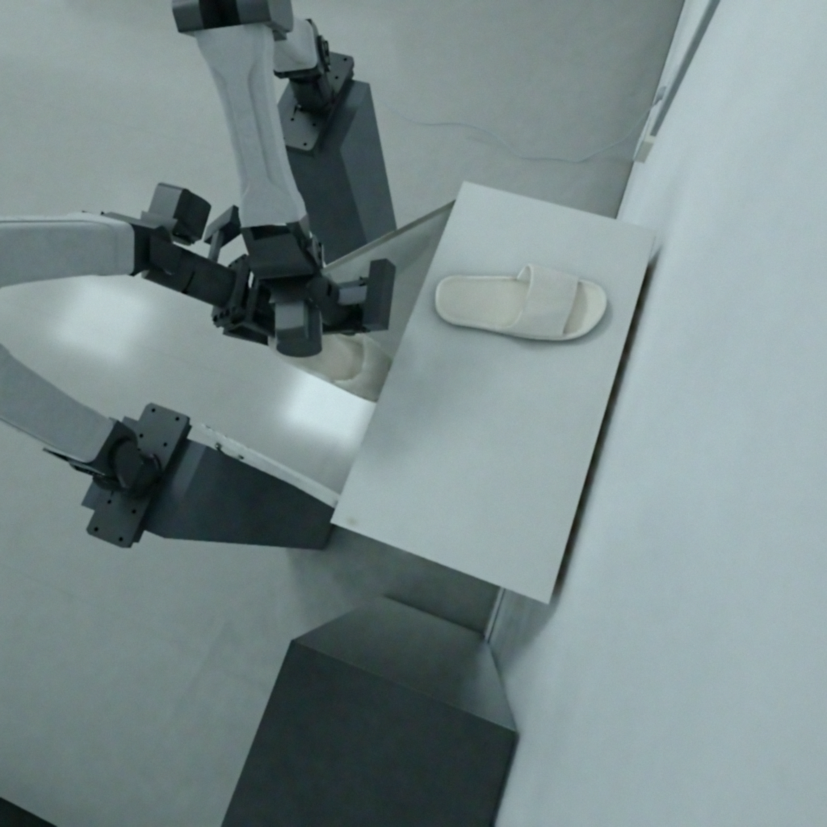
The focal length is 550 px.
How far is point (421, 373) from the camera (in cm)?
82.8
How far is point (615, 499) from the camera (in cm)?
62.2
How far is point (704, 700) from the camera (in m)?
0.294
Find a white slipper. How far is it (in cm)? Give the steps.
Pixel: (571, 316)
Opposite edges: (438, 283), (602, 315)
Size in the image = √((602 - 438)² + (315 - 283)²) = 167 px
Real size ≈ 24.9 cm
Distance = focal length × real size / size in the image = 550 × 24.9 / 167 = 82.0 cm
